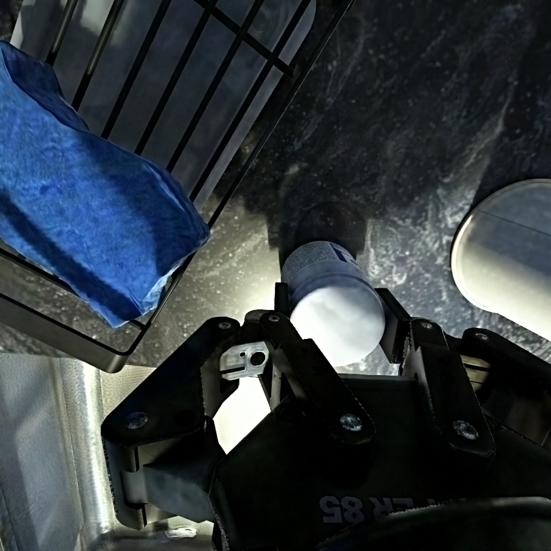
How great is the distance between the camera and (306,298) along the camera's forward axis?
137 millimetres

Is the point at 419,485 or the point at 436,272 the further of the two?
the point at 436,272

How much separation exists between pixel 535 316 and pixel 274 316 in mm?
128

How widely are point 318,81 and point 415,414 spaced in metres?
0.16

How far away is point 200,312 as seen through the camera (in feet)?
0.70

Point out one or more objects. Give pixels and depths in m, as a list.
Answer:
- black sponge holder (272,57): 0.132 m

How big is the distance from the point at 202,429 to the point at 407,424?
0.05 meters

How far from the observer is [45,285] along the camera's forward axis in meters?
0.21

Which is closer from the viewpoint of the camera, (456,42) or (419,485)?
(419,485)

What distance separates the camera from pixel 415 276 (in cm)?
20.5

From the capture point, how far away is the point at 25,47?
143 millimetres

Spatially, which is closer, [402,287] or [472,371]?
[472,371]

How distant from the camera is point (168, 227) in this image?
0.379 feet

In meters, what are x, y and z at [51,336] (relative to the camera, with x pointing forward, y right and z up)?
(0.115, -0.082, -0.022)

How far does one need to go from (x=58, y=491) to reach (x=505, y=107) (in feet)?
1.99

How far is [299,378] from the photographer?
0.08 m

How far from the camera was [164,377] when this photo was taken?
87 mm

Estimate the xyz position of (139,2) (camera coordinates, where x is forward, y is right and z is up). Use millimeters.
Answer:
(148, -64, 129)
